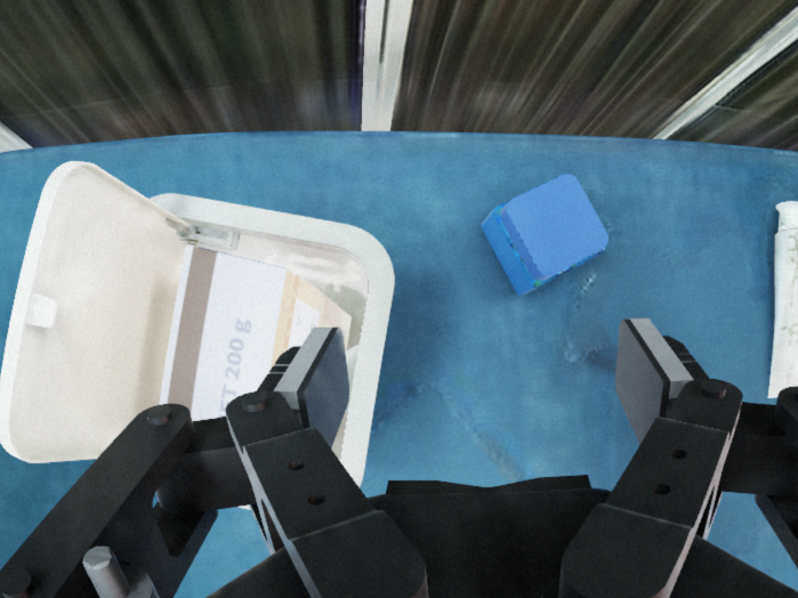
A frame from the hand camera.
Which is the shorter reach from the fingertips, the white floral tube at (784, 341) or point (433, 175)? point (433, 175)
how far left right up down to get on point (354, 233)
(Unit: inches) 2.3 inches left, 0.0 inches up
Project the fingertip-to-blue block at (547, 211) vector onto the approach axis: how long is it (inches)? about 10.4 inches
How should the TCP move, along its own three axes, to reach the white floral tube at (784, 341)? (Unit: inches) 11.1 inches right, 5.5 inches down, 12.0 inches forward
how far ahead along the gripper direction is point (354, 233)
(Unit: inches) about 5.1 inches
